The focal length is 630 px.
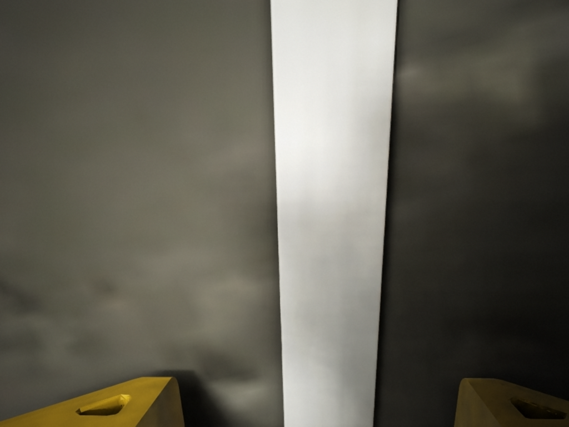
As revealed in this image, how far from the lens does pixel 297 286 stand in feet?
0.286

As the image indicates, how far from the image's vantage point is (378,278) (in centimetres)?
8.6

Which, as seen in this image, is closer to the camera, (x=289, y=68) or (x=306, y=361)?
(x=289, y=68)

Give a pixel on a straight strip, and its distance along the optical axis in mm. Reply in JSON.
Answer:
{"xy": [309, 65], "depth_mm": 73}

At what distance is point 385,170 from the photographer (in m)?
0.079

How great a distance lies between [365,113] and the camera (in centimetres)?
7.5

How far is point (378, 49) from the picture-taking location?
72mm

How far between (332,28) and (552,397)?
0.179 ft

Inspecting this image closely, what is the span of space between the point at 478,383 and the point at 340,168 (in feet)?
0.118

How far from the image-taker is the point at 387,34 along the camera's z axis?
7.1 cm

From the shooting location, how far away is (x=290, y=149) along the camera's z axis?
3.06 inches

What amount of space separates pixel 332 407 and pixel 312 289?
22mm

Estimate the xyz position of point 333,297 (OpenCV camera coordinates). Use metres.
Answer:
(0.007, 0.012, 0.088)

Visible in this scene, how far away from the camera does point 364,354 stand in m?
0.092

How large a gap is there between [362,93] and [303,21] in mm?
11

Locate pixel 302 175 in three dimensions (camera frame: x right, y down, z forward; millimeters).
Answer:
(2, -5, 79)
